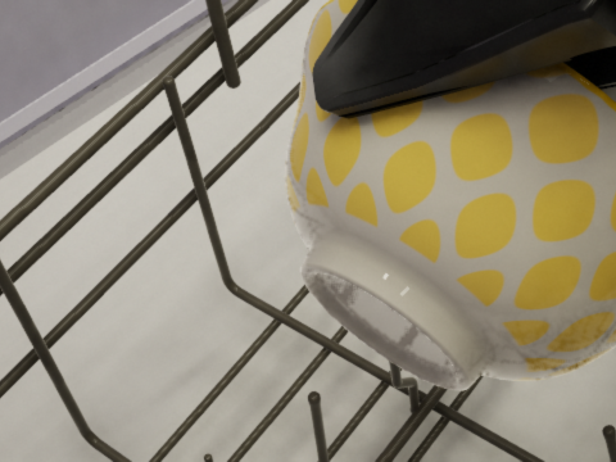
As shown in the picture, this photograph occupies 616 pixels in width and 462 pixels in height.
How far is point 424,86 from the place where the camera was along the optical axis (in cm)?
26.3

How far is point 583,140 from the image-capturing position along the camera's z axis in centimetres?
26.2

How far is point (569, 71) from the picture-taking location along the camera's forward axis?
0.261 m

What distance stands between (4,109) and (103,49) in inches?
2.54

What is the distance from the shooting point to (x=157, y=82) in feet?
1.415

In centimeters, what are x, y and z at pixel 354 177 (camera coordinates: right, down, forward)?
(1.1, -1.2, 28.0)

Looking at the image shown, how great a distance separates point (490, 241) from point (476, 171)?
16 millimetres

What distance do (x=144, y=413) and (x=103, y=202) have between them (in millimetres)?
127

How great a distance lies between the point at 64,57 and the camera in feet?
2.183

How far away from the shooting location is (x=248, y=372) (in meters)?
0.544

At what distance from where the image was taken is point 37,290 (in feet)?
1.922

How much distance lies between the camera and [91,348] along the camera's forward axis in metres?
0.562

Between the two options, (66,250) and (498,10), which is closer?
(498,10)

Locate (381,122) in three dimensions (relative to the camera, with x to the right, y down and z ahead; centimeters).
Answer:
(1.7, -2.4, 27.7)

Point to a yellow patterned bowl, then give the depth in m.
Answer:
(543, 194), 0.266 m

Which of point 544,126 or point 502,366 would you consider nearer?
point 544,126

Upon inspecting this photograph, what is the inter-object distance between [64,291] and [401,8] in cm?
34.9

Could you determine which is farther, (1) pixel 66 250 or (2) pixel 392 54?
(1) pixel 66 250
